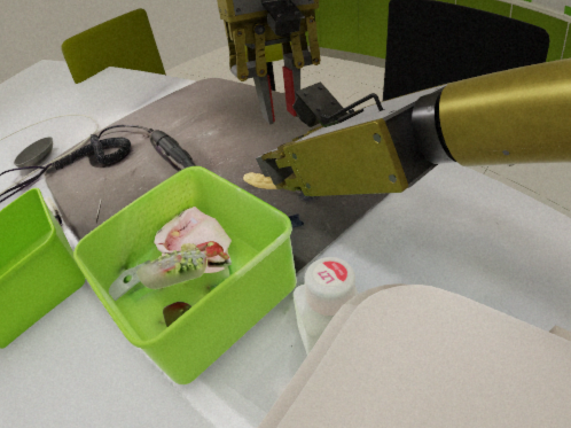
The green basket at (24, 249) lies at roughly 34.9 cm from the camera.
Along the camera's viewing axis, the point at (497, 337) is 10.2 cm out.
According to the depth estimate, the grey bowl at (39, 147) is 55.6 cm from the camera.
